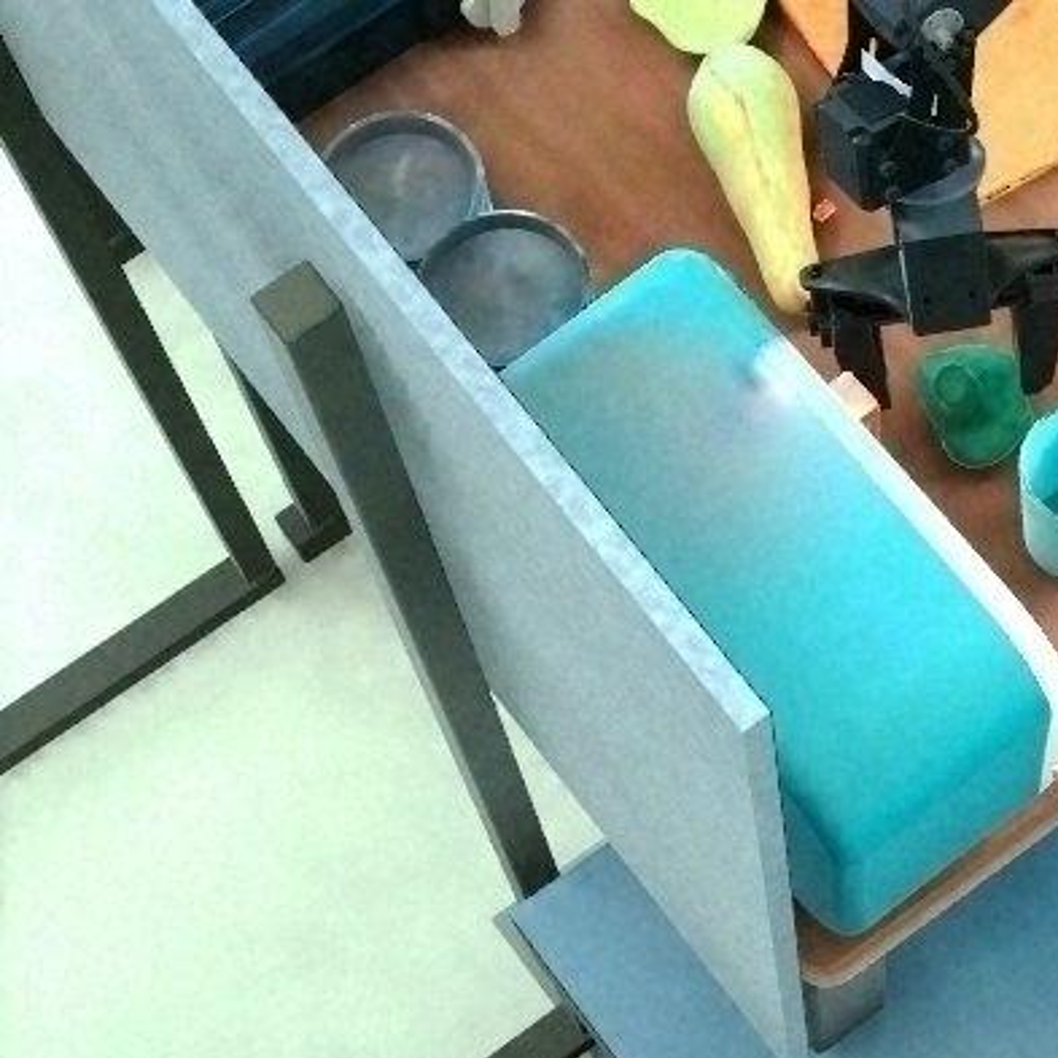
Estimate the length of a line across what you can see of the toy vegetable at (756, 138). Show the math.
Physical span ≈ 4.0 cm
Edges: (710, 161), (799, 118)
Apparent span = √((799 - 710)² + (161 - 118)²) = 99 px
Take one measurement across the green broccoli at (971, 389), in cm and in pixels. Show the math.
Physical span ≈ 4.8 cm
Edges: (957, 347), (995, 462)
Apparent span = √((995 - 957)² + (462 - 347)²) = 121 px
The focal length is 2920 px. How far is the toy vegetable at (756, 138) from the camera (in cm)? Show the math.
Distance from the camera = focal length · physical span / apparent span = 2920 · 4.0 / 99 = 118.0 cm
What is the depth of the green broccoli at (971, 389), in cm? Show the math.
Distance from the camera = focal length · physical span / apparent span = 2920 · 4.8 / 121 = 115.8 cm
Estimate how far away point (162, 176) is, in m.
1.113
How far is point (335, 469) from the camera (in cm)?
98.4
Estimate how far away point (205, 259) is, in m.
1.163
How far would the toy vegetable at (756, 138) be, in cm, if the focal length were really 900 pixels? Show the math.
Distance from the camera = focal length · physical span / apparent span = 900 · 4.0 / 99 = 36.4 cm
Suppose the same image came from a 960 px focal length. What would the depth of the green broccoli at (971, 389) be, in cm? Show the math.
Distance from the camera = focal length · physical span / apparent span = 960 · 4.8 / 121 = 38.1 cm
